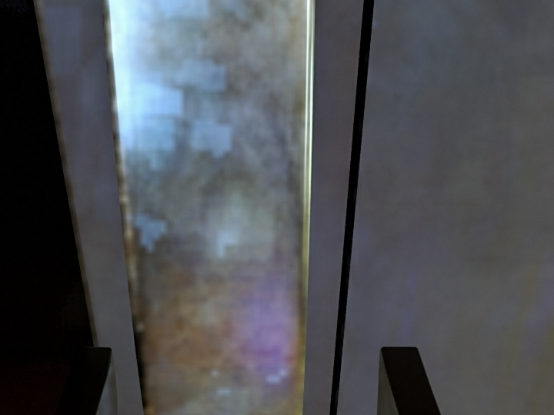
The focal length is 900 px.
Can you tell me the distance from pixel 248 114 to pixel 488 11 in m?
0.060

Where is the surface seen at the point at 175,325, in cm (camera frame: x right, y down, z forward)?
(-1.8, 2.1, 16.2)

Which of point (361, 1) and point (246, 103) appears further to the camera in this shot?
point (361, 1)

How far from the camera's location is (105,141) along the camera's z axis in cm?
18.6

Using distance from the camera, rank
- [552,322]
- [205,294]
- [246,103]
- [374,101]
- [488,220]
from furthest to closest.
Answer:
[552,322] → [488,220] → [374,101] → [205,294] → [246,103]

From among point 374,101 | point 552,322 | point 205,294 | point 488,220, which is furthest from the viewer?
point 552,322

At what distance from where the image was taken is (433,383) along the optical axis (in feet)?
0.794

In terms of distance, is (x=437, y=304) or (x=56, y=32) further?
(x=437, y=304)

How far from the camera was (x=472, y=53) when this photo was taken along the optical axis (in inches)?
6.97

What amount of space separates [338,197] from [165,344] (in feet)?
0.181

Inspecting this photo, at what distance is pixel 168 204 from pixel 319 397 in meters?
0.114

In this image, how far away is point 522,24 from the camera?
0.174 meters

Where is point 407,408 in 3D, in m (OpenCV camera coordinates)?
(0.022, 0.034, 0.153)

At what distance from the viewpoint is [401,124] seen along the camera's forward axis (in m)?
0.187

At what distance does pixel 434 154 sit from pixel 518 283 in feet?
0.152

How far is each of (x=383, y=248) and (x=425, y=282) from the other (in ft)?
0.052

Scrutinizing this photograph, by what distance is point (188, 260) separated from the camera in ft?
0.502

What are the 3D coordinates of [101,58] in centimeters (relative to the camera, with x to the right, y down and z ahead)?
(-3.4, -2.9, 17.3)

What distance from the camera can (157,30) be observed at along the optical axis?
0.132 metres

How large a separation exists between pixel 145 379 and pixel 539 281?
0.101 m

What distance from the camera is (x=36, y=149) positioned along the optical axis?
0.616 feet

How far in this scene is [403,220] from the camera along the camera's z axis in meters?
0.204

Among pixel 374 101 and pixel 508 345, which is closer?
pixel 374 101
